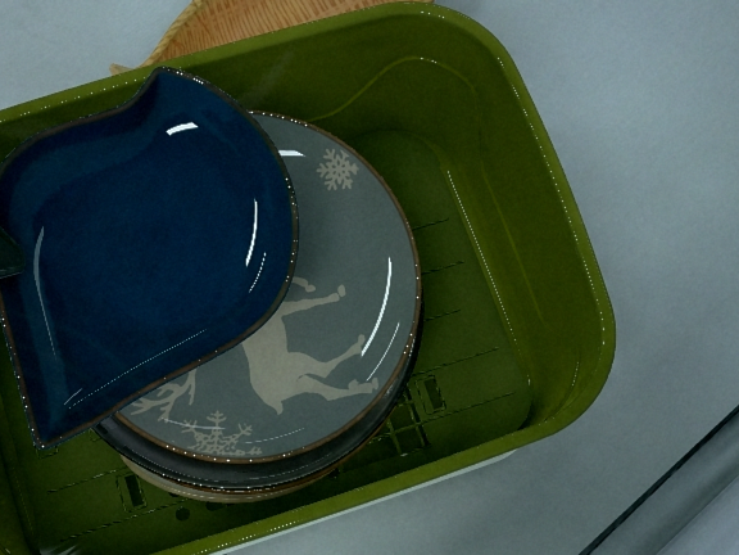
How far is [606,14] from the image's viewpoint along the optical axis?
1.14 metres

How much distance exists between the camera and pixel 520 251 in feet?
3.31

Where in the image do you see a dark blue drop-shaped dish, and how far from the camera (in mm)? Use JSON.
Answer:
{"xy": [123, 303], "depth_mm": 859}

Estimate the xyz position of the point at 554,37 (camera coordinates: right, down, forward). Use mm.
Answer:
(133, -171, 1136)

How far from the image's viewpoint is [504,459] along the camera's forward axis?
1.04m

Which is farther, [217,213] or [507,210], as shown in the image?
[507,210]

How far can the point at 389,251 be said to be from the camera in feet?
3.19

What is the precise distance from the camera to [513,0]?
1144 millimetres

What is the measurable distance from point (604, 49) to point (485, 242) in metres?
0.18

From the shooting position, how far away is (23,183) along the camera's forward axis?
0.85m

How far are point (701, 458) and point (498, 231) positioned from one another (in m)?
0.21

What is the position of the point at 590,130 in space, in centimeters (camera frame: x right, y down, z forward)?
(15.6, -10.3, 111.6)

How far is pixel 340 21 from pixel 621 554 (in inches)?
15.58

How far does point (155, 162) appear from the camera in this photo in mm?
884

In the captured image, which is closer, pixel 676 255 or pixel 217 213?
pixel 217 213

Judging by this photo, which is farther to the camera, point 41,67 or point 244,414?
point 41,67

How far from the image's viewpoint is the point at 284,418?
94.9cm

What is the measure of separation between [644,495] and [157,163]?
423 millimetres
